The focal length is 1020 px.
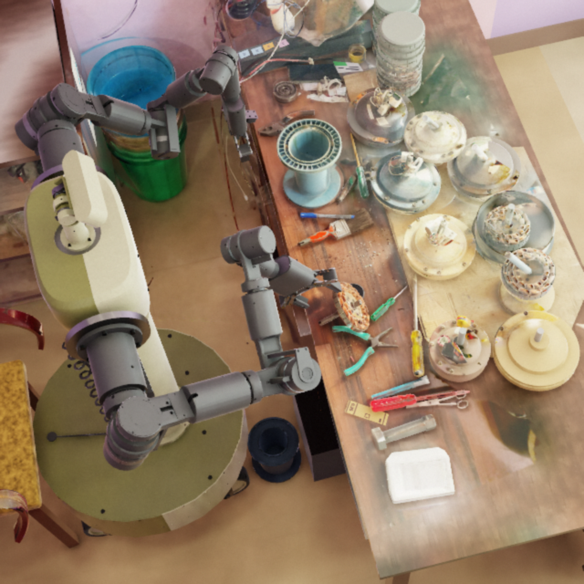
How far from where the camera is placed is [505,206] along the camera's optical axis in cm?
252.9

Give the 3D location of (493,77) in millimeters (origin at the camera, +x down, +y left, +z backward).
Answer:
(-597, -559, -2831)

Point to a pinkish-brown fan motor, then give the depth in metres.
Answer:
[455,349], 2.331 metres

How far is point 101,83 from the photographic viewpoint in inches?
128.19

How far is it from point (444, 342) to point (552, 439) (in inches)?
12.89

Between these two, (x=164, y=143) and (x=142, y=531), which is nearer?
(x=164, y=143)

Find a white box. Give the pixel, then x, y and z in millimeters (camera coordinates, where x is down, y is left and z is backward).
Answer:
(413, 474), at (409, -273, -2289)

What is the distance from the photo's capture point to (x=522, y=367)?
7.741 feet

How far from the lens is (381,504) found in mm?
2279

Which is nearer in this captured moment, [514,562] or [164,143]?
[164,143]

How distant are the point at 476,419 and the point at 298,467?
2.904 feet

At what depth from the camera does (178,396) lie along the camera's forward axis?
1.90 m

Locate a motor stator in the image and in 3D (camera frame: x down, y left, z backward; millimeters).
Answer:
[520, 278], at (-31, -540, -2407)

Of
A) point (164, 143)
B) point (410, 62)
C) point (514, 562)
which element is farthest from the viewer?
point (514, 562)

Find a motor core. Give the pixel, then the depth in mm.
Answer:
(349,303), 2442 mm

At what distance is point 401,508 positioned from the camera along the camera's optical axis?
7.453 ft

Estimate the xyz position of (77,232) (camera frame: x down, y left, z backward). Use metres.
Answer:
(-0.114, 0.411, -1.952)

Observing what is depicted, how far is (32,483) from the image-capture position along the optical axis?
263.4 centimetres

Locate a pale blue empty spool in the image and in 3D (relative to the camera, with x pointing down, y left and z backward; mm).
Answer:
[307, 182], at (-281, -41, -2603)

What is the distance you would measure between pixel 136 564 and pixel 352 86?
1.52 meters

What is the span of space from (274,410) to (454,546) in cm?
108.3

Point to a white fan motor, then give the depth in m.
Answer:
[432, 131], 2.591 m

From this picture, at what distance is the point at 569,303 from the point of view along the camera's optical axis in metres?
2.49
